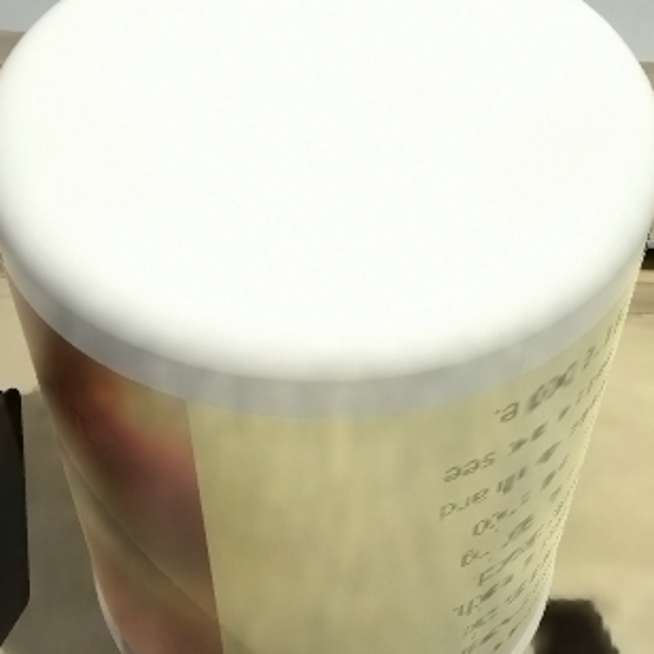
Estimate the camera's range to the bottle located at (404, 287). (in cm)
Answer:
About 7.2 centimetres
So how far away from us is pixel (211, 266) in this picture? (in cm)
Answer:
About 7.3 centimetres
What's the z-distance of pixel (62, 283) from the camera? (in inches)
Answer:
About 3.0 inches
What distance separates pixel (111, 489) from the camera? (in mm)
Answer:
About 93 millimetres
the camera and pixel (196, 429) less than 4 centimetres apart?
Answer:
No
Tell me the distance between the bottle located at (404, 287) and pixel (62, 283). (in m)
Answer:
About 0.023 metres
